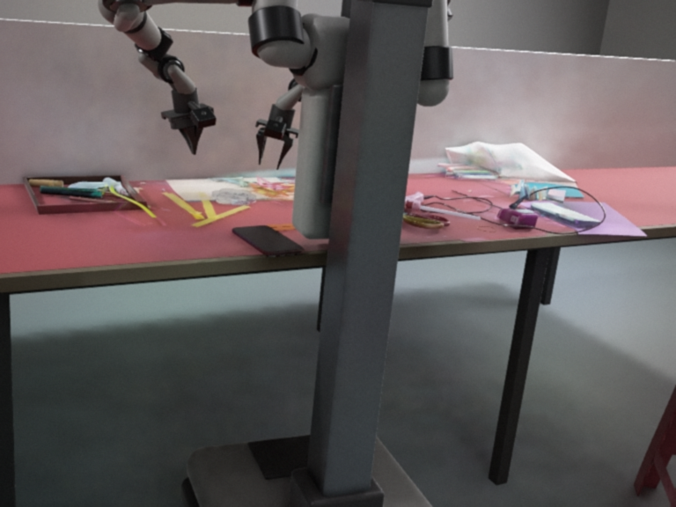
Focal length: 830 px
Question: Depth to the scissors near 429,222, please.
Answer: 6.1ft.

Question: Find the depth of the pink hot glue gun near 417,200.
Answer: 6.5ft.

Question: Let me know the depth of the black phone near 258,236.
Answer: 5.4ft.

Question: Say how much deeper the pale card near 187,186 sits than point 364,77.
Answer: 2.1ft.

